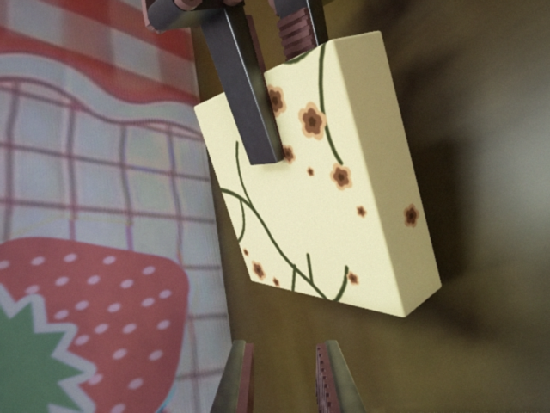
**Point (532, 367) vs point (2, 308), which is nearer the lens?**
point (532, 367)

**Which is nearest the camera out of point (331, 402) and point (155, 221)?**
point (331, 402)

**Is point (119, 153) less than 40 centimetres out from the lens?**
yes

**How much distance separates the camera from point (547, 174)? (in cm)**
17 centimetres

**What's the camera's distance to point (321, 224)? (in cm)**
17 centimetres

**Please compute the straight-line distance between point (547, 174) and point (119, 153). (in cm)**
28 centimetres

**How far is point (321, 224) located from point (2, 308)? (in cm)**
20 centimetres

